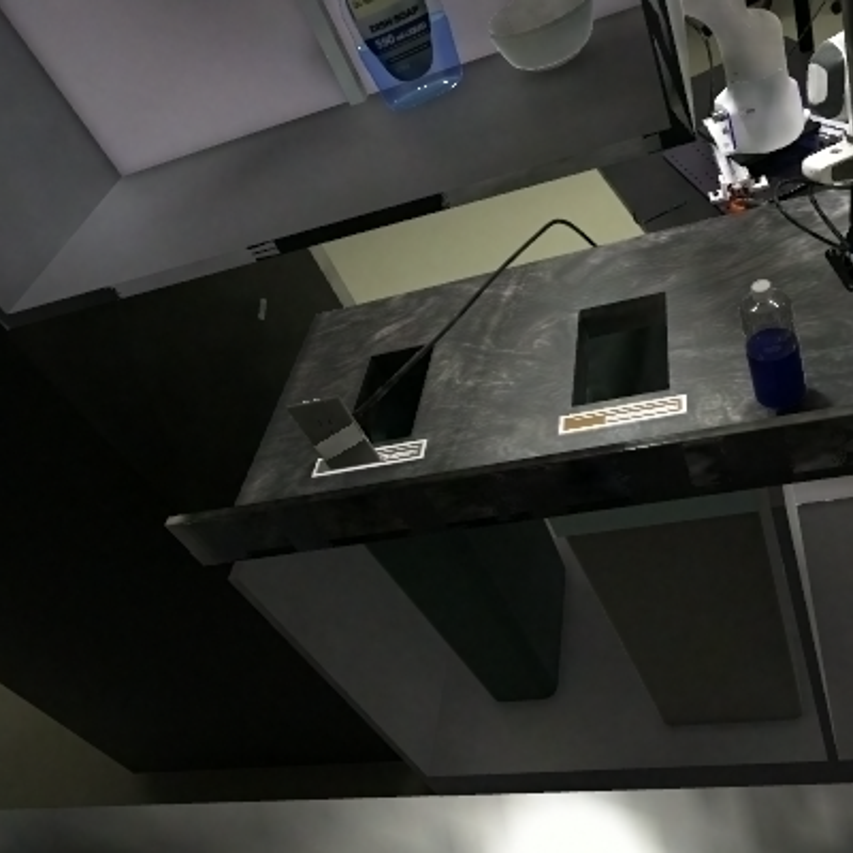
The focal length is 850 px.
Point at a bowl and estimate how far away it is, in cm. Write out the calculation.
Position in the image: (536, 30)
Edge pixels: (488, 36), (590, 36)
Span in the image = 590 − 488 = 102 px
Real span ≈ 10.5 cm
Distance = focal length × real span / span in the image = 850 × 10.5 / 102 = 87.5 cm
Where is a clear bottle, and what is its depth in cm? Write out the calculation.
Position in the image: (775, 323)
Edge pixels: (746, 353), (799, 345)
Span in the image = √((799 − 746)² + (353 − 345)²) = 54 px
Real span ≈ 6.4 cm
Distance = focal length × real span / span in the image = 850 × 6.4 / 54 = 100.7 cm
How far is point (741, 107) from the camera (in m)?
1.62
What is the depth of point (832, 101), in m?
0.96
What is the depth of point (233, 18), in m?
1.01
